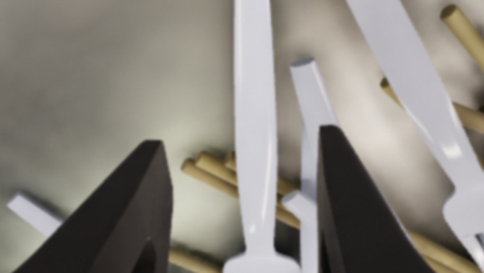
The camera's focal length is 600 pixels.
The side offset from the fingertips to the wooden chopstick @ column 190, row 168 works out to 0.02 m left.
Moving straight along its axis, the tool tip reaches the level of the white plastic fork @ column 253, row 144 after 0.04 m.
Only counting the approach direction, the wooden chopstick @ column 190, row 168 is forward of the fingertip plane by 0.04 m.
